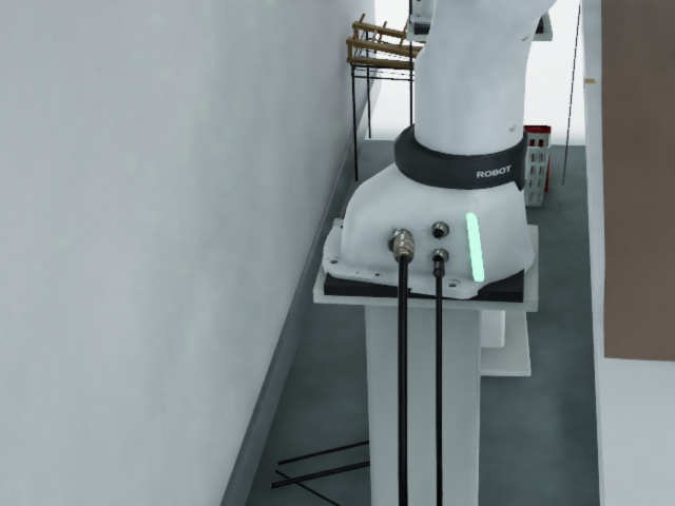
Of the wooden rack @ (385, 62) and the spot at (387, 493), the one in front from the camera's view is the spot at (387, 493).
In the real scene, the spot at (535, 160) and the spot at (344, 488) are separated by 1.10 metres, point to point.
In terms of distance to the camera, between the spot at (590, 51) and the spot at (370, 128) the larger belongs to the spot at (370, 128).
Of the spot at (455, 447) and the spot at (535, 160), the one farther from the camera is the spot at (535, 160).
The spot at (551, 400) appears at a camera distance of 2.20 metres.
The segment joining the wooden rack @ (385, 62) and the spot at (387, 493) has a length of 1.53 metres.
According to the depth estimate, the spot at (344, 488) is 2.01 metres from the camera.
